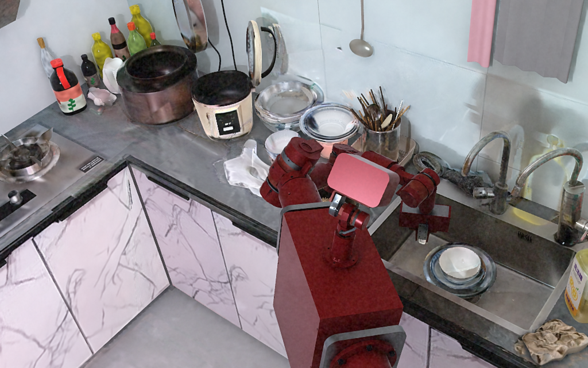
* **3D dist the cream rice cooker @ (229, 121) to the corner cabinet door @ (185, 256):** 0.61 m
* **the beige crumpled rag @ (549, 342) vs the corner cabinet door @ (185, 256) farther:** the corner cabinet door
* **distance camera to the cream rice cooker @ (229, 121):** 2.38 m
* **true distance the spot at pixel (365, 238) to the pink packet @ (109, 99):** 1.64 m
* **range the beige crumpled rag @ (549, 342) to the large brown pot @ (148, 94):** 1.59 m
* **distance from camera to the pink packet @ (109, 99):** 2.69 m
* **more distant: the spot at pixel (61, 253) or the spot at pixel (365, 238):** the spot at pixel (61, 253)
